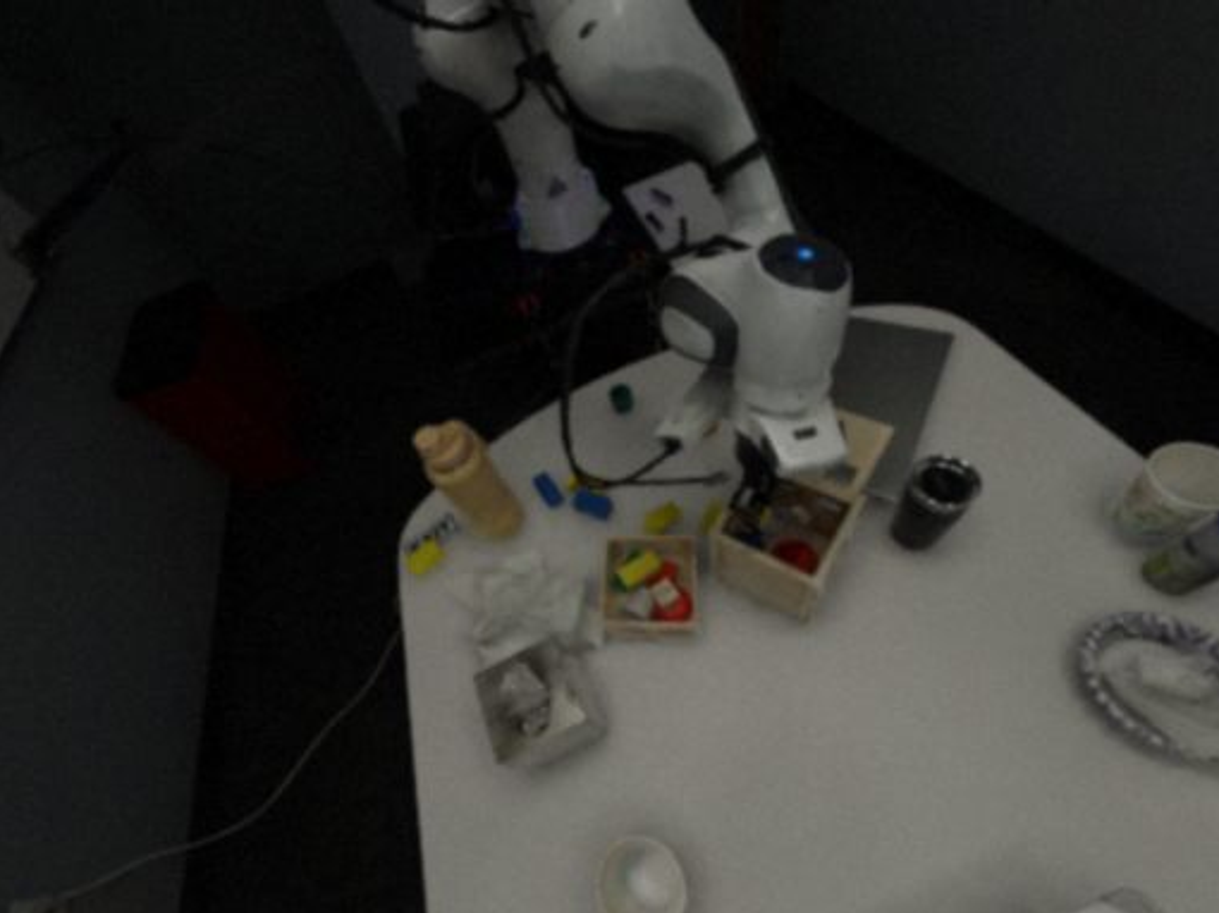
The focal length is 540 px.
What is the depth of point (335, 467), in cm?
210.1
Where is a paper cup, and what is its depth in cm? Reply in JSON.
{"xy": [1191, 495], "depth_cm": 65.0}
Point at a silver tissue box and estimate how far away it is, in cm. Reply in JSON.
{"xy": [515, 699], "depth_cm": 64.2}
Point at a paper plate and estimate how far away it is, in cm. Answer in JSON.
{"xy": [1117, 648], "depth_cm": 62.7}
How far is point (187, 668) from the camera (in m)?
1.586
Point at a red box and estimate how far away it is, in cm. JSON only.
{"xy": [187, 335], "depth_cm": 172.5}
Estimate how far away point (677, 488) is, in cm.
88.6
